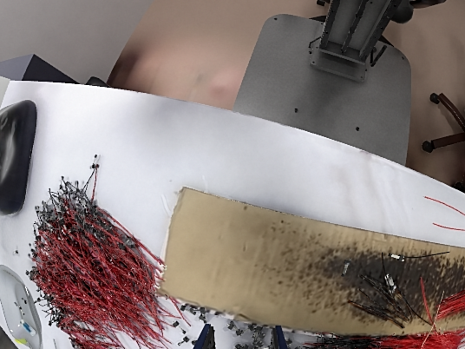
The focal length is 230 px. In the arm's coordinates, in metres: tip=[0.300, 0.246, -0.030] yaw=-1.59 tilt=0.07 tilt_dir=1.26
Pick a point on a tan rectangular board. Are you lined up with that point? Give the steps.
Tan rectangular board: pixel (252, 267)
Going straight down, the gripper lands at: (251, 302)
Gap right in the picture ~ 0.002 m
Gap up in the picture ~ 0.036 m
Picture right, in the arm's axes = (cos(yaw), sin(yaw)) = (cos(-1.59), sin(-1.59)) = (-0.019, -1.000)
Picture up, in the arm's axes = (-sin(yaw), cos(yaw)) = (1.000, -0.019)
Move = gap right * picture right + gap up * picture up = 0.002 * (-0.019, -1.000) + 0.036 * (1.000, -0.019) = (0.036, -0.003) m
Goal = tip + move = (0.300, 0.246) + (0.036, -0.003) = (0.336, 0.243) m
Length of the move = sqrt(0.036**2 + (-0.003)**2) = 0.036 m
Lined up (within 0.02 m)? 0.036 >= 0.02, so no
